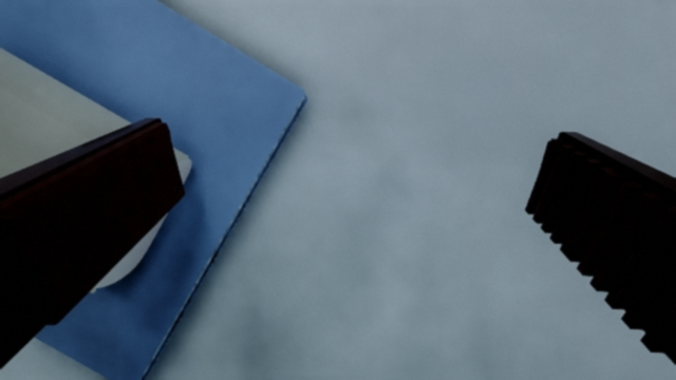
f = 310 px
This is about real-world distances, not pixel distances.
Find the distance between pixel 180,95 and pixel 623,17. 0.186 m
does pixel 329,190 exceed 0.2 m in distance from the camera no
If I'm looking through this camera, how far away is pixel 504,64? 0.130 m
How far back from the lens is pixel 180,95? 0.121 m
Distance, pixel 504,64 to pixel 329,190? 0.092 m
distance from camera to pixel 285,267? 0.136 m
Distance of pixel 221,185 from the lens? 0.123 m
From this vantage point, how far off is pixel 623,17? 0.128 m
